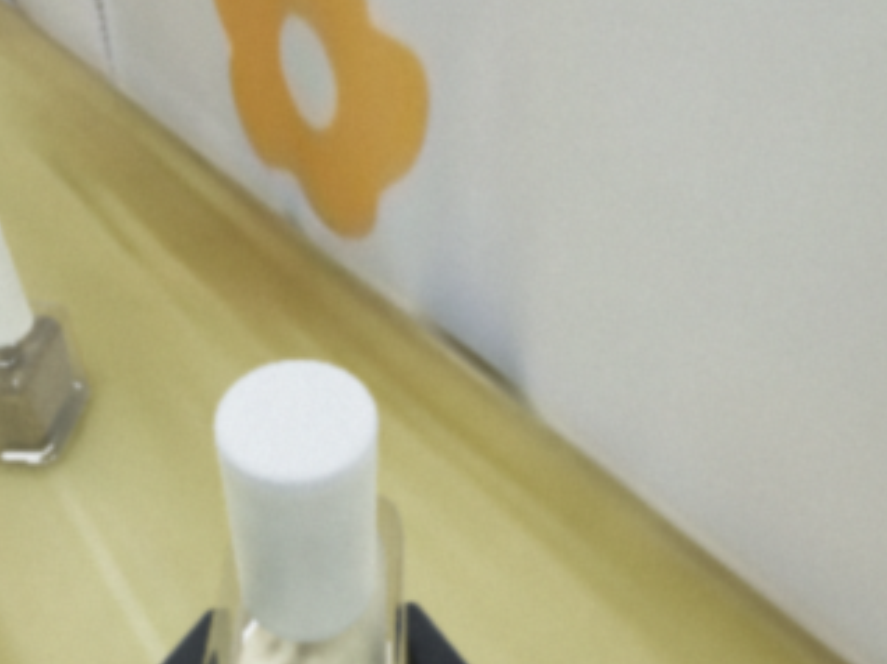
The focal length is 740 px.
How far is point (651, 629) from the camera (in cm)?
17.6
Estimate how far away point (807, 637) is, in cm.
17.5
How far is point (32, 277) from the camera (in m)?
0.265
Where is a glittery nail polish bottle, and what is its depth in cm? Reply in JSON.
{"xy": [48, 389], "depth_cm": 19.4}
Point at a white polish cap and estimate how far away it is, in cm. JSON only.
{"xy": [322, 559], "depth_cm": 7.1}
